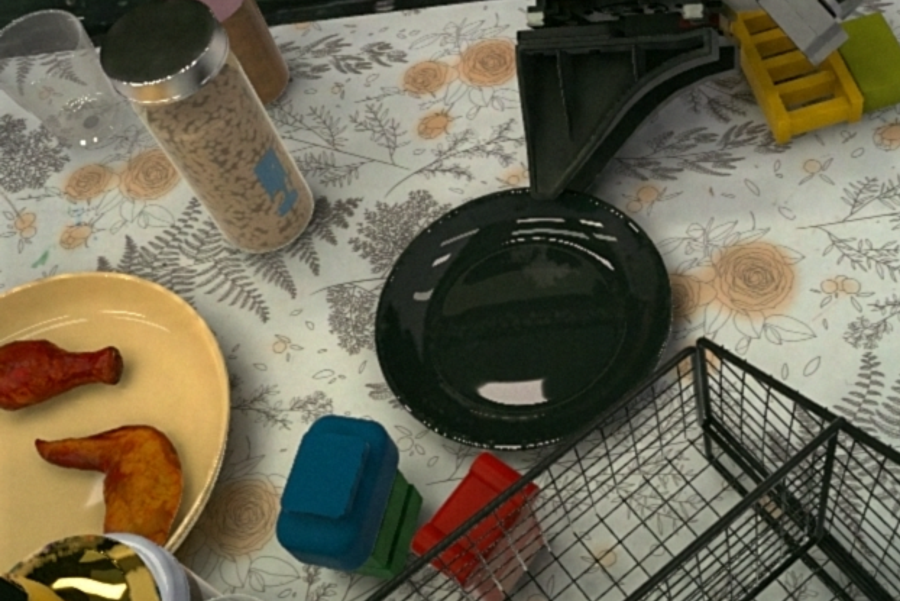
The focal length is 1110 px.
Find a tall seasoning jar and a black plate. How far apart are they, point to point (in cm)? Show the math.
Tall seasoning jar: at (235, 174), depth ≈ 57.1 cm
Black plate: at (562, 343), depth ≈ 56.5 cm
Offset across the image ≈ 18.9 cm
Depth offset = 57.1 - 56.5 = 0.6 cm
Total distance = sqrt(offset across the image^2 + depth offset^2) = sqrt(18.9^2 + 0.6^2) = 18.9 cm
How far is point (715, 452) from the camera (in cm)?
52.9
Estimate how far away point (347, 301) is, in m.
0.606
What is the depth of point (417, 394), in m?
0.553
